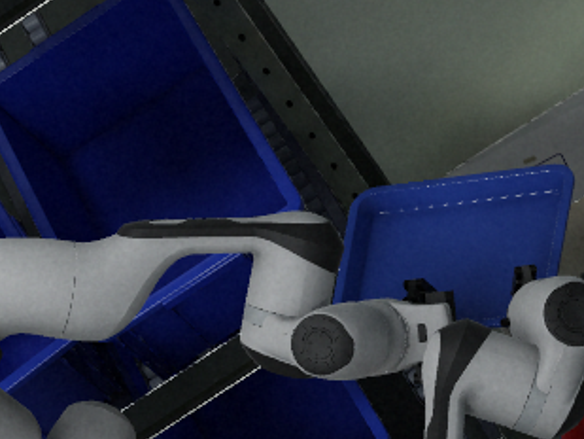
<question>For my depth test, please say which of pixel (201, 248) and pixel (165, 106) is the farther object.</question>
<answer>Pixel (165, 106)</answer>
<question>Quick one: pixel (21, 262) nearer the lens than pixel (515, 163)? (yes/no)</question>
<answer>Yes</answer>
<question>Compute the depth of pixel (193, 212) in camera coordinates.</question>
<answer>3.48 m</answer>
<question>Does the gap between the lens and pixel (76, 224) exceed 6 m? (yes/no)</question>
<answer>No</answer>
